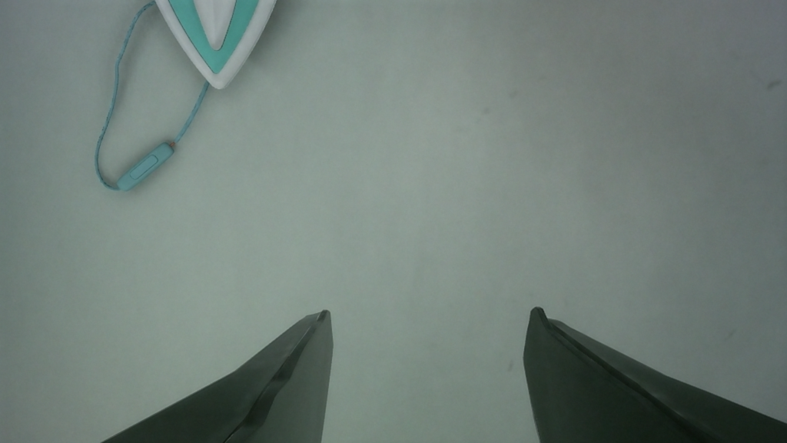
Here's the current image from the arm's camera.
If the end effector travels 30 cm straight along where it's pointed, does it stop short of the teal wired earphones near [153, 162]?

No.

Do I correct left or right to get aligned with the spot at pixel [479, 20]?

right

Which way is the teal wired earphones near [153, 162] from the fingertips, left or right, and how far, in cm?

Estimate: 11.1 cm to the left.

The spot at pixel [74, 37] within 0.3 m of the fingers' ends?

Yes.

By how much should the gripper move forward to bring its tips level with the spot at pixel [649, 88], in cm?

About 16.0 cm along the axis.

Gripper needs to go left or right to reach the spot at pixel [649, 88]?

Right, judging by the image.

